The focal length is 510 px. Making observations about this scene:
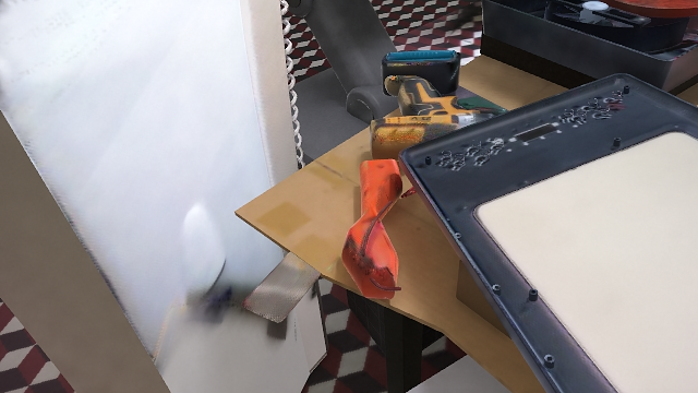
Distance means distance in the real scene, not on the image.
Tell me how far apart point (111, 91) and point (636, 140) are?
502 millimetres

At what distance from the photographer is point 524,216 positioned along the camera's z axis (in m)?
0.431

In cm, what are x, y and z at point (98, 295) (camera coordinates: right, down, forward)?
(-28.1, 11.1, 57.2)

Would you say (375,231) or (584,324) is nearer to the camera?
(584,324)

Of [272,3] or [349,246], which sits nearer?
[349,246]

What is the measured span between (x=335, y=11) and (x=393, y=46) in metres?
0.179

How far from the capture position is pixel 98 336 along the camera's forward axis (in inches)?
26.57

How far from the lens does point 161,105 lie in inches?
20.85

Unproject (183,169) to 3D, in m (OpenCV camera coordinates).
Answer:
(-0.188, -0.030, 0.580)

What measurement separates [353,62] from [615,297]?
1.055 metres

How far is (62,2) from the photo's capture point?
42.8cm

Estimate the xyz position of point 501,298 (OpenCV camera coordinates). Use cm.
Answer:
(10.9, 7.3, 36.6)

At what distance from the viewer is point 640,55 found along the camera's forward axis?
0.563m

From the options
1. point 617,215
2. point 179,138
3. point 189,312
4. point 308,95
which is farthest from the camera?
point 308,95

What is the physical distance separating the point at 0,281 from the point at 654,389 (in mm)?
813

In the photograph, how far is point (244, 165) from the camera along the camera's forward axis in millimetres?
685

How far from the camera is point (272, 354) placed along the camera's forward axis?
2.997 feet

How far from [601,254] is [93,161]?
0.455 meters

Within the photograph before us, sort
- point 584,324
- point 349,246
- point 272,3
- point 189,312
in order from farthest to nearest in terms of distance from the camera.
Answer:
point 189,312 → point 272,3 → point 349,246 → point 584,324

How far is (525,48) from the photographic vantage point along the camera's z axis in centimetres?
69.9

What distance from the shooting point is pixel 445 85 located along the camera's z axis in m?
0.730

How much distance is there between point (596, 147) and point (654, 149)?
0.161 ft
